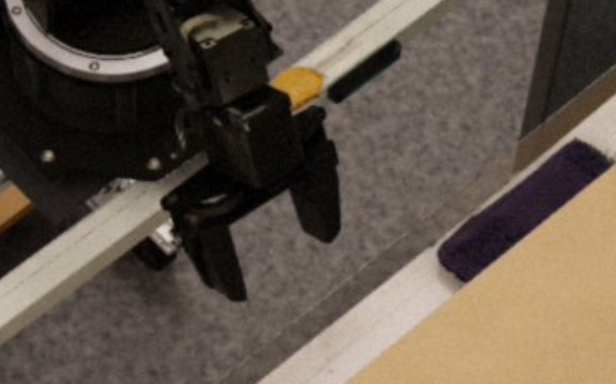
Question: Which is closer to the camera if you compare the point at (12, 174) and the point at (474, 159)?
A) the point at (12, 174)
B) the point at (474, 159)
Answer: A) the point at (12, 174)

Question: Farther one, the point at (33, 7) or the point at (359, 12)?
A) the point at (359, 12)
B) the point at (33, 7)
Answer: A) the point at (359, 12)

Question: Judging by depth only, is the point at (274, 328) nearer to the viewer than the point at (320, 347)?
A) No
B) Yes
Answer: A) No

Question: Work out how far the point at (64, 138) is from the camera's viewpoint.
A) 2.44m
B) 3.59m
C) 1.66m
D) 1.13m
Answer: C) 1.66m

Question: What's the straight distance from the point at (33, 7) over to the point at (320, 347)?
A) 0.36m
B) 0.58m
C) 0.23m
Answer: C) 0.23m

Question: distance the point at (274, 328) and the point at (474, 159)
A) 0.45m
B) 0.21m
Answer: B) 0.21m

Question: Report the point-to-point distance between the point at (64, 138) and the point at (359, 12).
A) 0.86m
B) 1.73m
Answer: A) 0.86m

